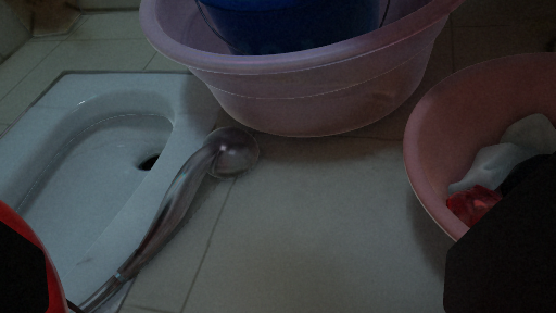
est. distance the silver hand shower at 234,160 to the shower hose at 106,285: 8.9 inches
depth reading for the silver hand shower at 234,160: 23.0 inches
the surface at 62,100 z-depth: 33.2 inches
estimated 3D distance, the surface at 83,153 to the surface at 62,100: 4.6 inches
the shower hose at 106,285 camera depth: 19.6 inches
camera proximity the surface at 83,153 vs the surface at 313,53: the surface at 313,53
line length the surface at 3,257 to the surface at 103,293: 19.1 inches
